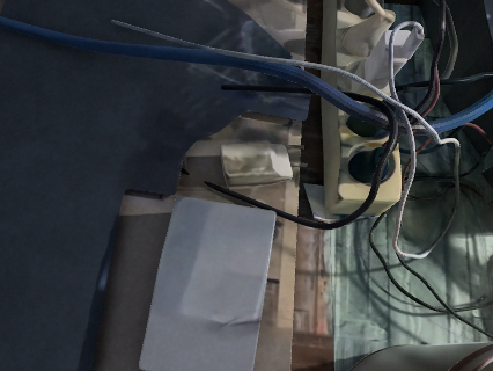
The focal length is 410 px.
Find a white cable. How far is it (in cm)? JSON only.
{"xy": [402, 203], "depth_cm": 30.6}
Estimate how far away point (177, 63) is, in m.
0.400
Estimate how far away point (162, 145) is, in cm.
37.6
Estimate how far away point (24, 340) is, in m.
0.328
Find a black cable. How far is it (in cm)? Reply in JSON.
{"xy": [363, 206], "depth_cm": 29.6}
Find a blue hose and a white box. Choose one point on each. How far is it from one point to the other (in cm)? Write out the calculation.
Blue hose: at (381, 122), depth ≈ 30.3 cm
White box: at (197, 329), depth ≈ 29.6 cm
Gap across the image ≈ 20.6 cm
Depth gap = 30.3 − 29.6 = 0.7 cm
Total distance = √(gap across the image² + depth gap²) = √(20.6² + 0.7²) = 20.6 cm
